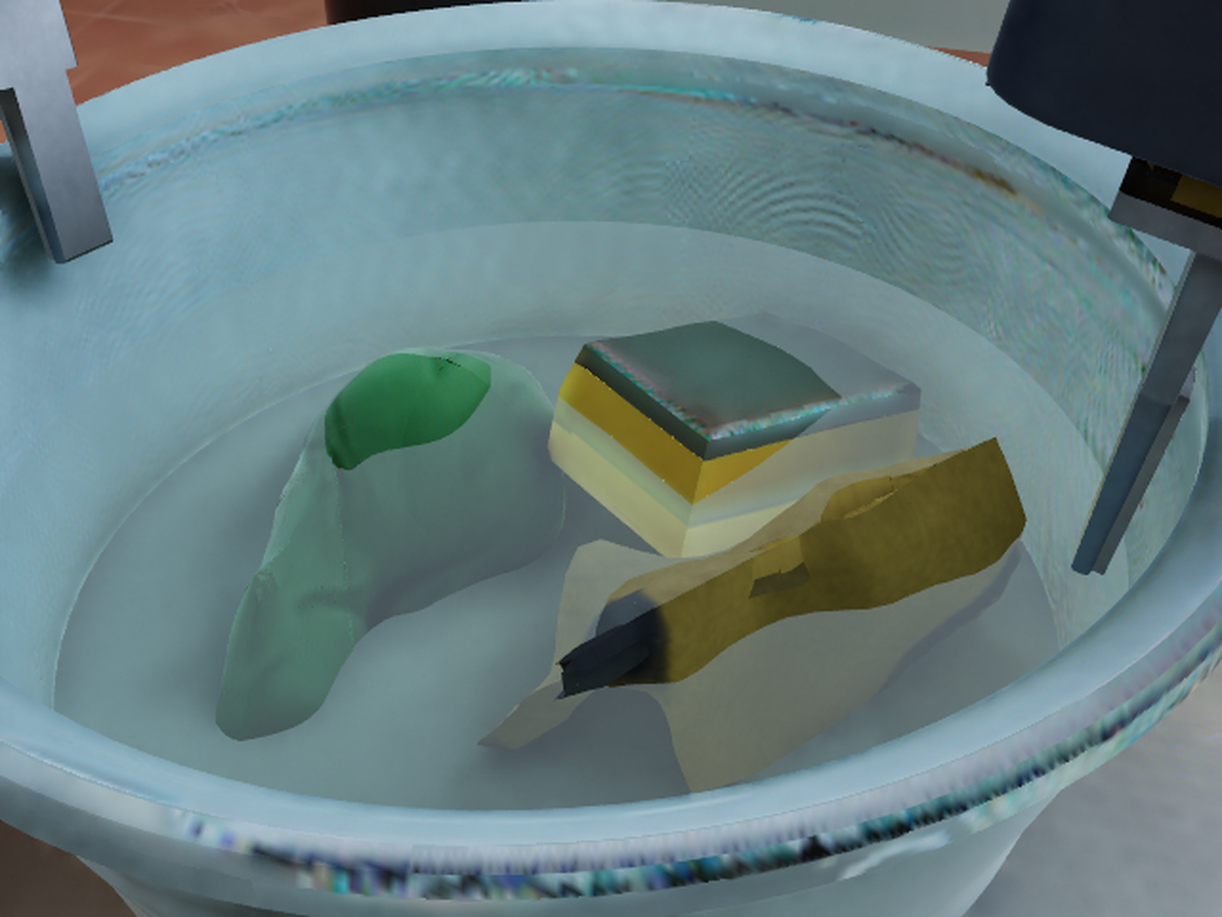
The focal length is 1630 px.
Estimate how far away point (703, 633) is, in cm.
38.7
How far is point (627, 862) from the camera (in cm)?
26.1
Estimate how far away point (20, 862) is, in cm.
71.6
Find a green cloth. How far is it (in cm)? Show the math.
Location: (365, 419)
Opposite edges: (324, 427), (490, 370)
Size in the image = √((490 − 324)² + (427 − 370)²) = 176 px
Physical size ≈ 5.3 cm
Depth = focal length × physical size / size in the image = 1630 × 5.3 / 176 = 49.1 cm
